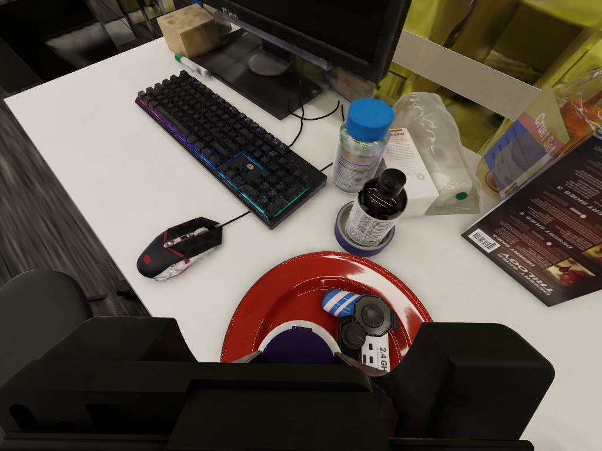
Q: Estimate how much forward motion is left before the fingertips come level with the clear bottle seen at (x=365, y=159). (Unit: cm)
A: roughly 22.8 cm
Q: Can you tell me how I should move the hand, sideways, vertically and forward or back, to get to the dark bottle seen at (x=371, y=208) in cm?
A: right: 8.3 cm, up: 5.6 cm, forward: 14.7 cm
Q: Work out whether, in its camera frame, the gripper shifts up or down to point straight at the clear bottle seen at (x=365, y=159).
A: up
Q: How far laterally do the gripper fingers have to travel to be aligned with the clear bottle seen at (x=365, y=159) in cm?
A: right: 9.3 cm
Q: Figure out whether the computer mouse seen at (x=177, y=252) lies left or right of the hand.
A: left
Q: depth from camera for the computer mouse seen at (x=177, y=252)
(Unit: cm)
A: roughly 31.3 cm
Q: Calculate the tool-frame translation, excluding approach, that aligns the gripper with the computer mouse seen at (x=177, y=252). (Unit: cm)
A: left: 16.6 cm, down: 1.5 cm
